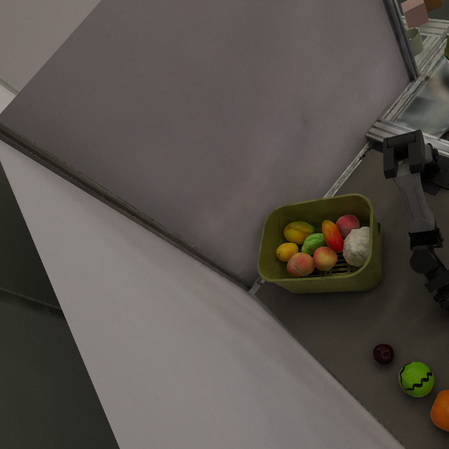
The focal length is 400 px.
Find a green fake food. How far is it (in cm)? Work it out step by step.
Position in the image: (413, 372)
Edge pixels: (404, 390), (428, 366)
Apparent size = √((428 − 404)² + (390 − 366)²) = 34 px
Actual size ≈ 8.5 cm
Depth = focal length × actual size / apparent size = 400 × 8.5 / 34 = 100.0 cm
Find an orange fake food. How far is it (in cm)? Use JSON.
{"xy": [442, 416], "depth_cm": 92.6}
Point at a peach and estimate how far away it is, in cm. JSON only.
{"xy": [304, 264], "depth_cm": 129.6}
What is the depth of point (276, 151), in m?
1.311
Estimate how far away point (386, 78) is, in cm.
148.0
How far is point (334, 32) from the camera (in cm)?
124.1
